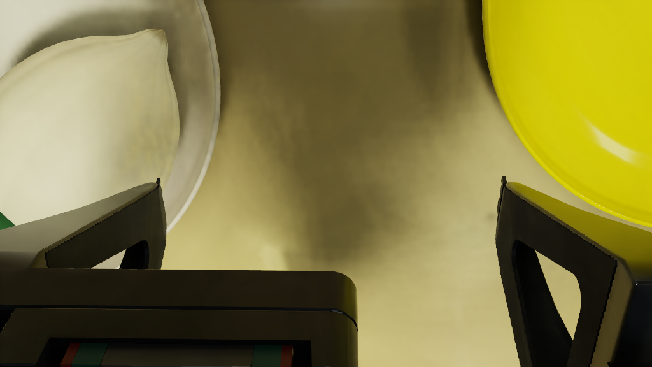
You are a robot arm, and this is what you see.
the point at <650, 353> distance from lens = 4.6 inches
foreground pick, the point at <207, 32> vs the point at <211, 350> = The point at <211, 350>
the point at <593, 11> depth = 10.8 inches
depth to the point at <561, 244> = 5.5 inches
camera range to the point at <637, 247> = 4.8 inches
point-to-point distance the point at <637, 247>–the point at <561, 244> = 0.7 inches
